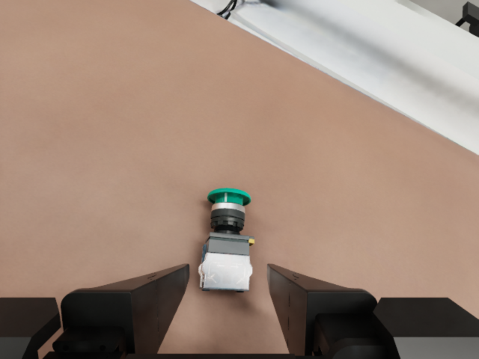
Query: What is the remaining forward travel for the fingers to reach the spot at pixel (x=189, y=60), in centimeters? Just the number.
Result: 17.5
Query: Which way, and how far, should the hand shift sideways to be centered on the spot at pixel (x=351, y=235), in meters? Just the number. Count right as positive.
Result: +0.127
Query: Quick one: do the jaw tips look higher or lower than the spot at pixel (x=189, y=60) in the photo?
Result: Lower.
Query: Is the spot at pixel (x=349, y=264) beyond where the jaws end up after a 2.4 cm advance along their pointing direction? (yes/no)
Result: Yes.
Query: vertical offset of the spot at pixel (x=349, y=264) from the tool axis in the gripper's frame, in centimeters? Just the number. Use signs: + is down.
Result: +2.7
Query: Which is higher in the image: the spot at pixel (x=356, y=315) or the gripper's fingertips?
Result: The gripper's fingertips.
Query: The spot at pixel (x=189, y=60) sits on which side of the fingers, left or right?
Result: left
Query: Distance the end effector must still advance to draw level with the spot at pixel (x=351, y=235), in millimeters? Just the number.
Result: 76
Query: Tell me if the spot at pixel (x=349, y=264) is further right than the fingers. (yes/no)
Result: Yes.
